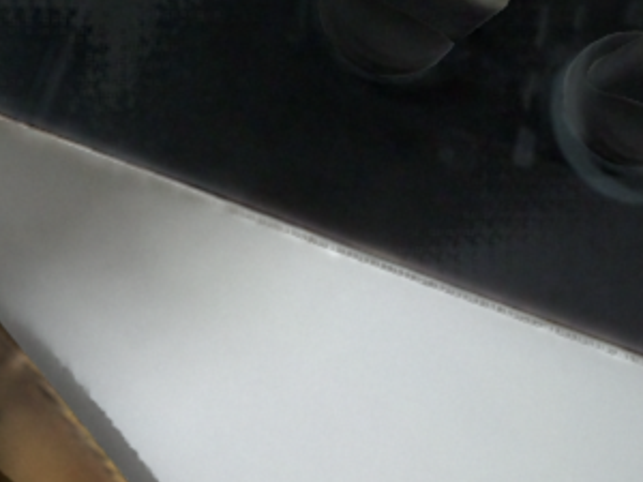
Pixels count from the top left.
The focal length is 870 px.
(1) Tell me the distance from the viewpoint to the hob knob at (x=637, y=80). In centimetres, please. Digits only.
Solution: 22.8
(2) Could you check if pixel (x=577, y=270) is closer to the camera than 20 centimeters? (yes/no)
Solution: No.
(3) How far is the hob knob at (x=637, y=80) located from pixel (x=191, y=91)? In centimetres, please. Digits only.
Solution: 11.1
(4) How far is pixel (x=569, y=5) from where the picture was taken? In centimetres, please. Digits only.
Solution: 25.8
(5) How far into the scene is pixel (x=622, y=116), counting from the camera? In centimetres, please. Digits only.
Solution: 23.8
